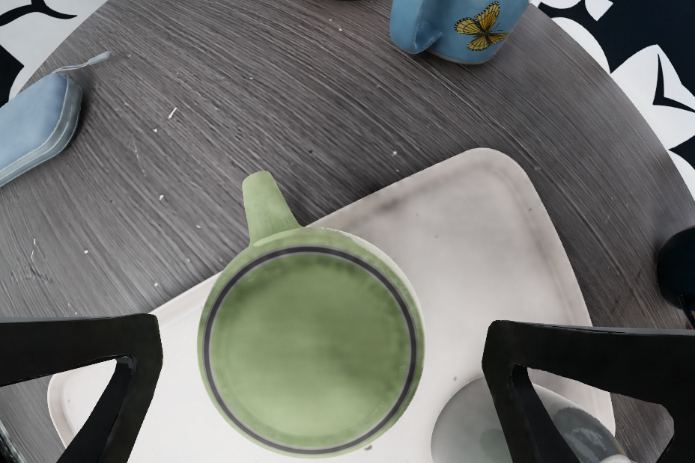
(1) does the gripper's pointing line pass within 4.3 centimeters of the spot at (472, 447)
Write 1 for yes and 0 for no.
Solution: 0
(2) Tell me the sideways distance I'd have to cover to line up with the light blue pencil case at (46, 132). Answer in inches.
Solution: 8.5 inches to the left
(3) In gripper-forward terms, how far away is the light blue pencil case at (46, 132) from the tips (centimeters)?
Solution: 12.0 centimeters
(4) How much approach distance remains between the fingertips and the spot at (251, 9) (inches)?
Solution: 7.6 inches
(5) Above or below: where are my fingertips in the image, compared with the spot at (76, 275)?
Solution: below
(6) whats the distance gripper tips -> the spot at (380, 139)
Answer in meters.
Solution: 0.160 meters
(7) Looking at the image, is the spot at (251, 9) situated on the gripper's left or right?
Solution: left
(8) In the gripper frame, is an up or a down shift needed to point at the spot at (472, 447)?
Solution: down
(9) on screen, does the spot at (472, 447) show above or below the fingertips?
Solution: below
